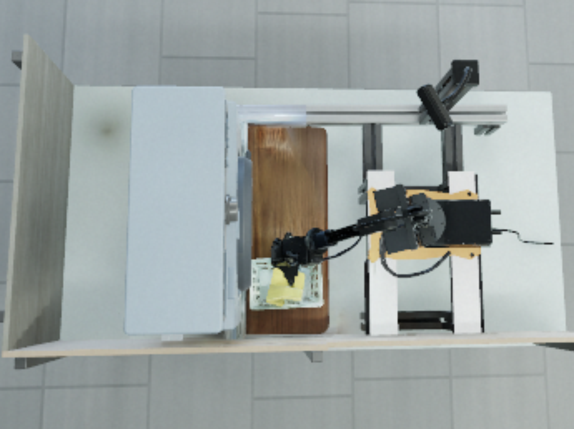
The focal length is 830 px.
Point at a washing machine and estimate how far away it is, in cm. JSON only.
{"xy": [170, 281], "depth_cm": 123.1}
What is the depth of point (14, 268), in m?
1.403
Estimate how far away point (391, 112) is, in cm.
179.1
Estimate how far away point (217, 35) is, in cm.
270.2
